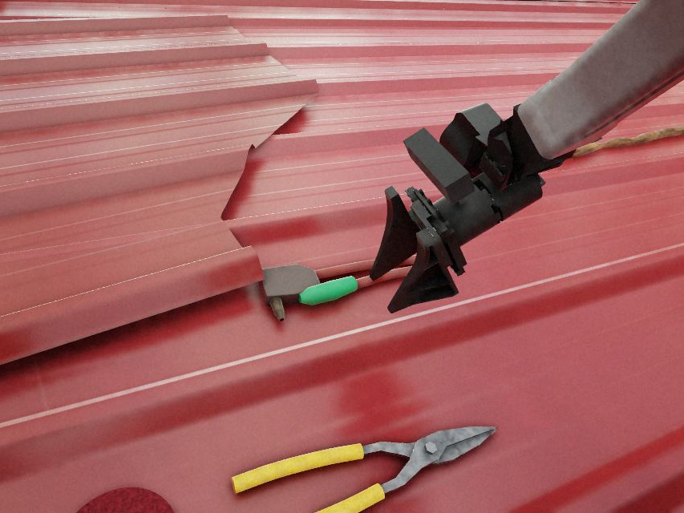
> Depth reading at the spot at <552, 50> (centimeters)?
about 184.8 cm
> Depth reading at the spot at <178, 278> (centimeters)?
about 59.7 cm
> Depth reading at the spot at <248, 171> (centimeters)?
about 91.2 cm
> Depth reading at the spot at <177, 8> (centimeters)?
about 162.8 cm
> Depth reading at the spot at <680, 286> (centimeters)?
about 83.0 cm
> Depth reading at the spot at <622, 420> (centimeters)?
about 60.1 cm
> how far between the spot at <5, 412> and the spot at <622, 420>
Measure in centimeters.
about 70.3 cm
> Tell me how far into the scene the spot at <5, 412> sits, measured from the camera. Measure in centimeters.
about 48.5 cm
